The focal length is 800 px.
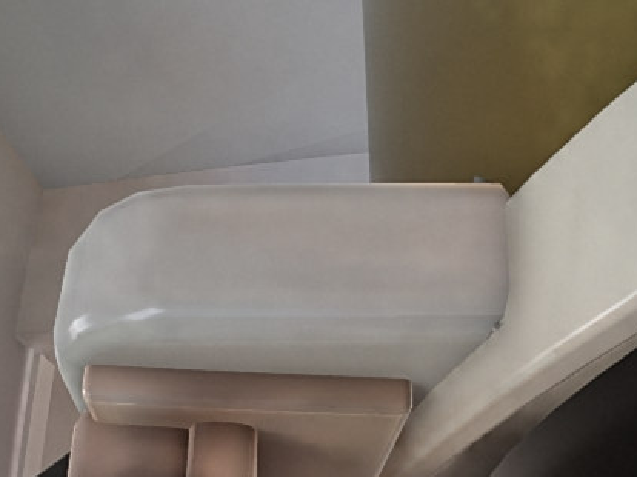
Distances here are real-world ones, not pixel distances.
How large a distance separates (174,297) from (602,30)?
40mm

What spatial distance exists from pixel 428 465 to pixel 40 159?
383 millimetres

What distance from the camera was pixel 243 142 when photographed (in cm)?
40.3

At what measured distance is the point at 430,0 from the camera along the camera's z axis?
0.096 metres

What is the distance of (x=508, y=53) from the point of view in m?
0.073

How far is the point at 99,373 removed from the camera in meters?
0.064

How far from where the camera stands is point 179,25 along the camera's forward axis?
334mm

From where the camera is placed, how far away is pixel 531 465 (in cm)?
8.4

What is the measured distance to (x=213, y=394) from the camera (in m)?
0.064

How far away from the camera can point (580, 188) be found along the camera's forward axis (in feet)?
0.177

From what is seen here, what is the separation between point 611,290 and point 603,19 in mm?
25

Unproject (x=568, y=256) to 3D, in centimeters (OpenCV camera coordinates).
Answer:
(1.7, 0.1, 5.3)

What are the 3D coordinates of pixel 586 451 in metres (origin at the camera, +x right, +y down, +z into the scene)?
(0.026, 0.020, 0.072)

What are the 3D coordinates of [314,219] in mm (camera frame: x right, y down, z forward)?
(0, -2, 63)

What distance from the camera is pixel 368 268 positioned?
61mm
